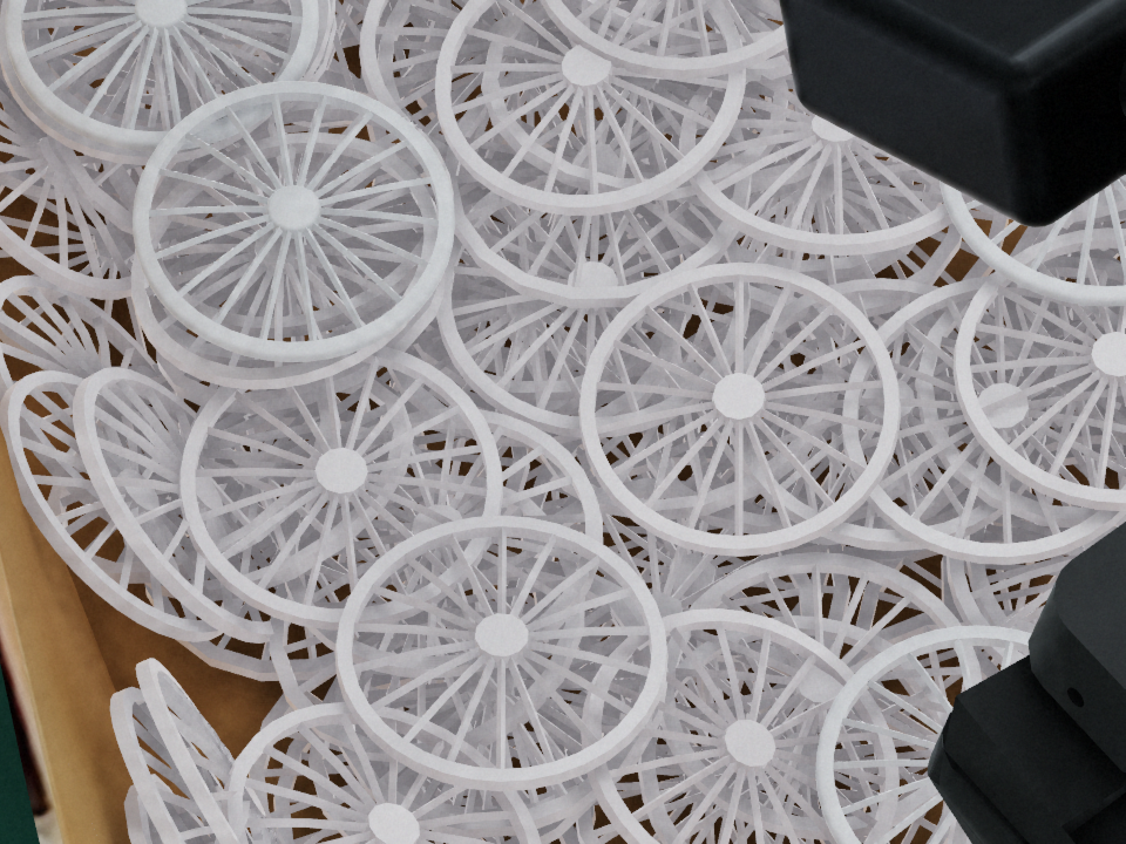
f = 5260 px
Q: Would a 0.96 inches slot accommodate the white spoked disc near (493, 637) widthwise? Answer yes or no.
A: No
